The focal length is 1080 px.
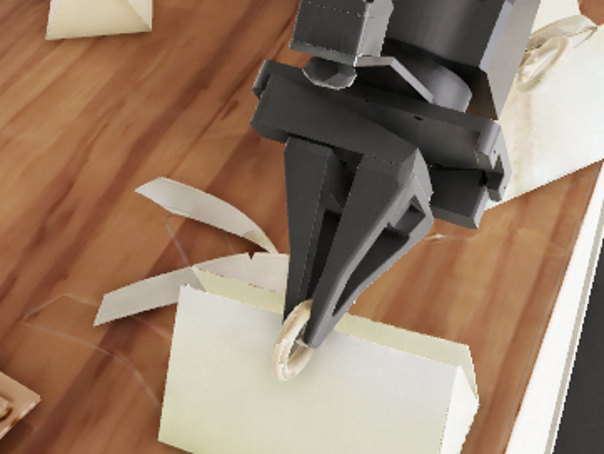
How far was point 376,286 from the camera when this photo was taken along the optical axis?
0.569m

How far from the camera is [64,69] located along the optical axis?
0.718m

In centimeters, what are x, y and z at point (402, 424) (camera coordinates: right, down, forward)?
(4.1, 8.1, 45.0)

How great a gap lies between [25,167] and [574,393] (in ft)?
2.851

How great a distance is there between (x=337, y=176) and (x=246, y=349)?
88 millimetres

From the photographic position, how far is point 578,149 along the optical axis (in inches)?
24.73

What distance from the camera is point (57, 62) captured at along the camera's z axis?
28.52 inches

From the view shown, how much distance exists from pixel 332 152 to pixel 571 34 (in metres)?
0.229

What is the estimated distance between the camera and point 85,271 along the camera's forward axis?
58.1 centimetres

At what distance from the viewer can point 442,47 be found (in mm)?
431

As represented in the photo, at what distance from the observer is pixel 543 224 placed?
0.600 metres

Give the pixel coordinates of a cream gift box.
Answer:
(286,403)

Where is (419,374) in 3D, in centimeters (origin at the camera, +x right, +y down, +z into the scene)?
(4.7, 6.0, 44.3)

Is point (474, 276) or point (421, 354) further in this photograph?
point (474, 276)

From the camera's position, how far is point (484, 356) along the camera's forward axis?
0.534 m

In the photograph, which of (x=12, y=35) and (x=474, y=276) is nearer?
(x=474, y=276)

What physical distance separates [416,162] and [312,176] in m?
0.040

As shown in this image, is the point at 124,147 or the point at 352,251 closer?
the point at 352,251
